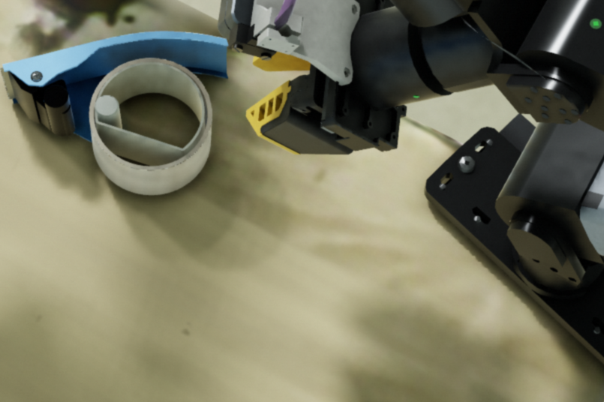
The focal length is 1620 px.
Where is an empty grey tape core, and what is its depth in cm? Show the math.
Position in the image: (178, 170)
Edge pixels: (150, 57), (150, 194)
Size in the image = 194 - 57 = 137 px
True size: about 9.4 cm
Distance = focal length * true size / size in the image = 1620 * 9.4 / 137 = 111.2 cm
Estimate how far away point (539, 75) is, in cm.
82.5
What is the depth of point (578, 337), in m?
1.091
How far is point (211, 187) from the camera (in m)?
1.129
